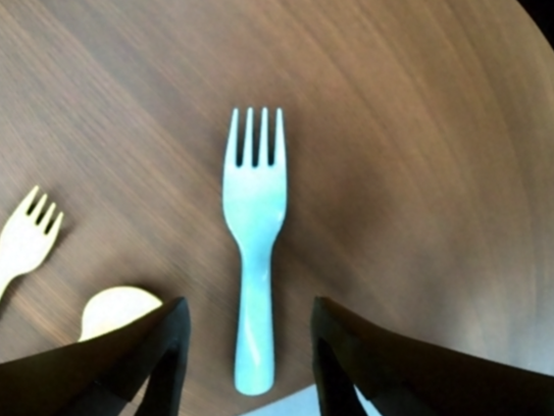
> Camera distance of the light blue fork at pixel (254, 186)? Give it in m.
about 0.119 m
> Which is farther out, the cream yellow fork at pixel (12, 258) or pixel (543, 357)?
pixel (543, 357)
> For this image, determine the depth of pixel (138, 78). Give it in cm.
about 9.9 cm
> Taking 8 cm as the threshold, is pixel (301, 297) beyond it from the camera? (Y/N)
Y
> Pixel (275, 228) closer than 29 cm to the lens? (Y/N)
Y
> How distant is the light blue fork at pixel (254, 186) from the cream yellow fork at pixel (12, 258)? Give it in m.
about 0.123 m
